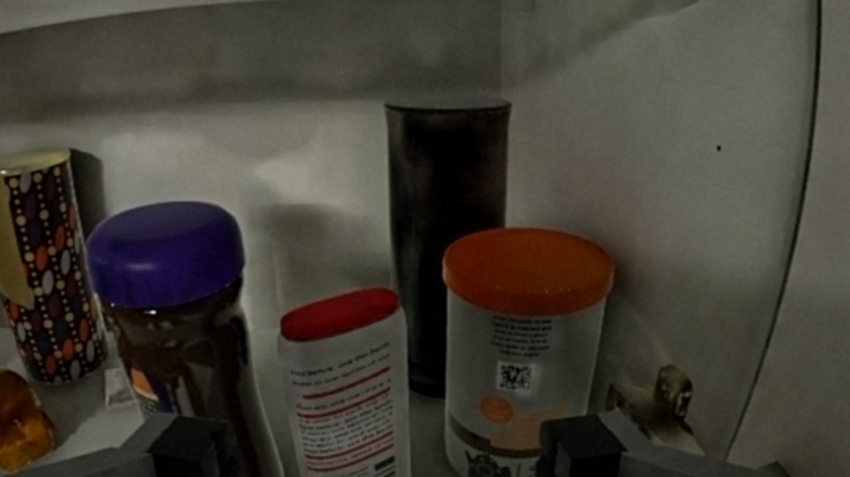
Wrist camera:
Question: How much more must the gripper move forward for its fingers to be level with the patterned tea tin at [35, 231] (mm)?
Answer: 184 millimeters.

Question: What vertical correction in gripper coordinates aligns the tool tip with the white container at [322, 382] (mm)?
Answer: 21 millimeters down.

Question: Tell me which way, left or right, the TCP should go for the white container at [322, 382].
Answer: Left.

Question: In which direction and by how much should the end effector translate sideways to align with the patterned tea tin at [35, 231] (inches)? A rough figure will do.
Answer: 9 inches to the left.

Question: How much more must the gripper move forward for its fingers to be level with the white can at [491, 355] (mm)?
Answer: 115 millimeters.

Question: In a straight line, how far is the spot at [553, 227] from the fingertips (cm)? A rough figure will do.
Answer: 22 centimeters.

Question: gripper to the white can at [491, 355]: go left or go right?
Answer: Right.

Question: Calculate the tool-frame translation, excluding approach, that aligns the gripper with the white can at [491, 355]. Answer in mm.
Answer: 41 millimeters to the right, 24 millimeters down.

